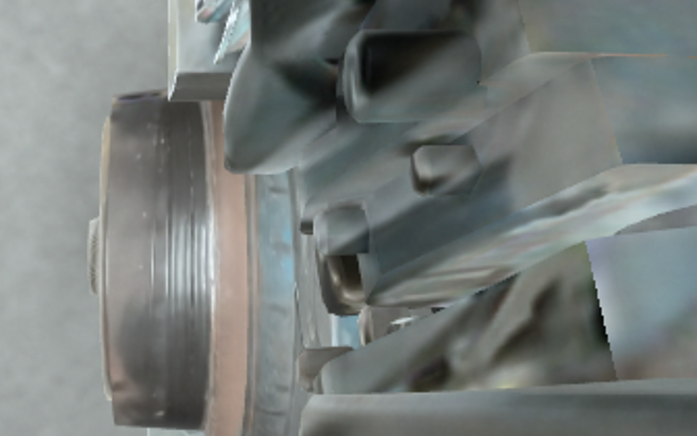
How far away does the spot at column 554, row 5 sit from the point where this was shot?
13.3 cm.
Tell me the distance between the camera and the spot at column 490, row 397.
7.2 cm.
The spot at column 681, row 277 — depth?
11.9 cm.
Could you tell me how far apart the spot at column 490, row 397 and the spot at column 683, row 146 really are?
7.3 cm.
From where this photo was taken, how far away is the spot at column 496, row 291?
13.2 cm.
